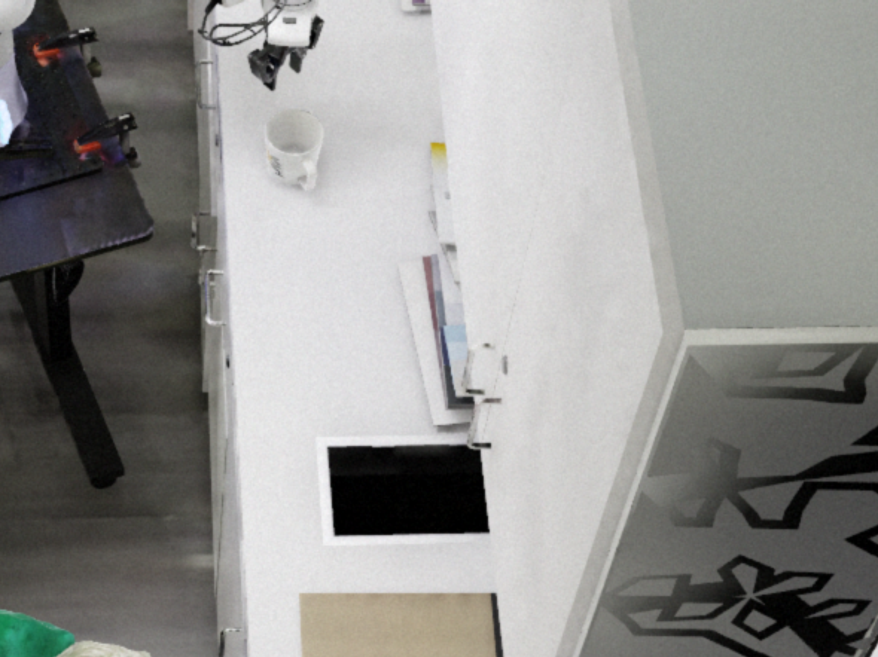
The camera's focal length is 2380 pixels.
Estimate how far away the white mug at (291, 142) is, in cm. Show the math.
True span ≈ 12.1 cm
Edges: (284, 184), (298, 108)
Span in pixels = √((298 - 284)² + (184 - 108)²) = 77 px
Distance = focal length × true span / span in pixels = 2380 × 12.1 / 77 = 374.0 cm
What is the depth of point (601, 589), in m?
2.354
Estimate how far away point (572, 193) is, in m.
2.375
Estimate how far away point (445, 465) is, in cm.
361.3
